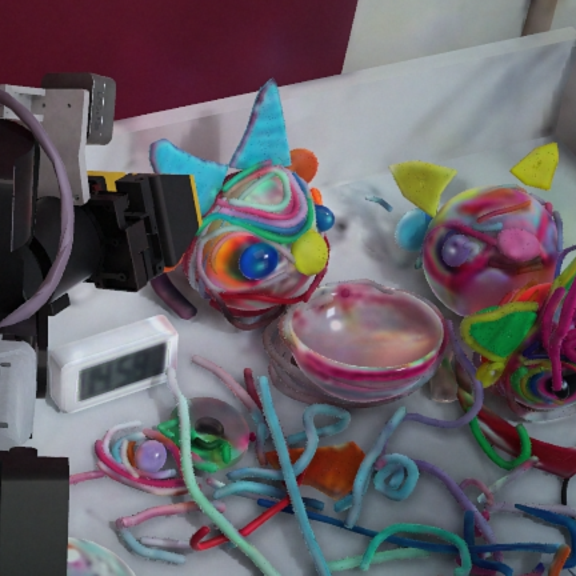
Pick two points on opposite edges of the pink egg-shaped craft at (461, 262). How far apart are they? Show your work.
True size ~ 9.1 cm
Edges: (450, 309), (480, 186)
Size in the image = sqrt((480 - 450)**2 + (309 - 186)**2) = 127 px
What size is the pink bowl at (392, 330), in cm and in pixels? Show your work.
True size ~ 12.6 cm
Edges: (263, 343), (447, 343)
Size in the image = 447 - 263 = 184 px
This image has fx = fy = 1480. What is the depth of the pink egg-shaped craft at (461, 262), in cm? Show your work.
Distance from the camera = focal length * true size / size in the image = 1480 * 9.1 / 127 = 106.0 cm
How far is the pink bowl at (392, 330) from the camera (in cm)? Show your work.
Distance from the camera = focal length * true size / size in the image = 1480 * 12.6 / 184 = 101.3 cm
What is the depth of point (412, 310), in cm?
103.0
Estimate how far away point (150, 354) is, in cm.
99.5
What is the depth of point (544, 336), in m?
0.953
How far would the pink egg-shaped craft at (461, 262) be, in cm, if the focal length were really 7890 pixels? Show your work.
Distance from the camera = focal length * true size / size in the image = 7890 * 9.1 / 127 = 565.3 cm
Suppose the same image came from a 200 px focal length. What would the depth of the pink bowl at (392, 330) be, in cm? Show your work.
Distance from the camera = focal length * true size / size in the image = 200 * 12.6 / 184 = 13.7 cm
